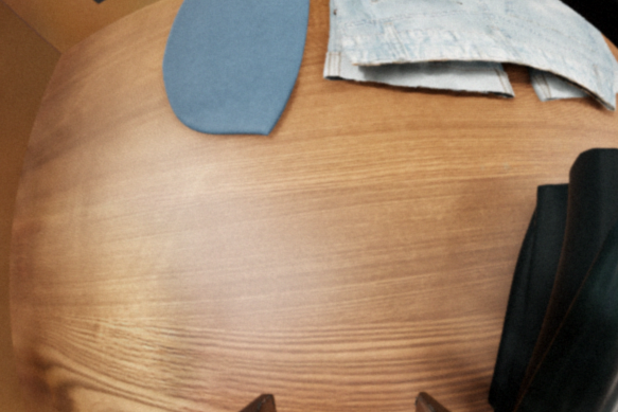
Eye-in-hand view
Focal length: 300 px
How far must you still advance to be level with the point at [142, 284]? 166 millimeters
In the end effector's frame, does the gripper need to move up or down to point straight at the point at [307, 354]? Down
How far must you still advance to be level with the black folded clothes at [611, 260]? 54 millimeters
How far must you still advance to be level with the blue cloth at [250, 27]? 256 millimeters
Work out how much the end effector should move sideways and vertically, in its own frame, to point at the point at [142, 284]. Left 204 millimeters, down 25 millimeters
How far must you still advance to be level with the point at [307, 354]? 141 millimeters
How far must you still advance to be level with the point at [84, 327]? 151 millimeters
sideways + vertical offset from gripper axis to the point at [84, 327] Left 306 millimeters, down 85 millimeters
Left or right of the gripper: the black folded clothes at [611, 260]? Right
